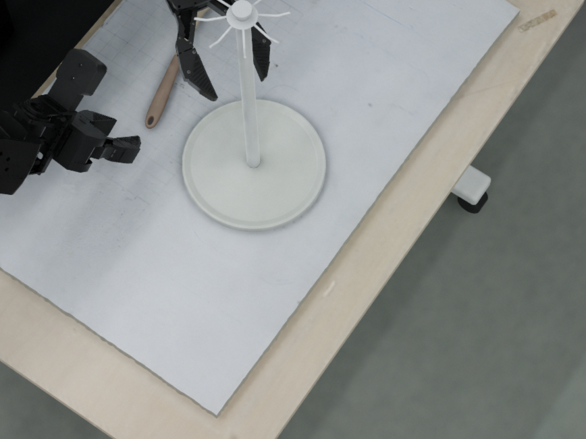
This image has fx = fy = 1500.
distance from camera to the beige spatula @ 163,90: 2.21 m.
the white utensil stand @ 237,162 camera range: 2.17 m.
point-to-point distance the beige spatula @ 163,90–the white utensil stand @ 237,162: 0.16 m.
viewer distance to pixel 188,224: 2.14 m.
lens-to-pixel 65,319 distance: 2.11 m.
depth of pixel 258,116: 2.20 m.
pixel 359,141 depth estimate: 2.20 m.
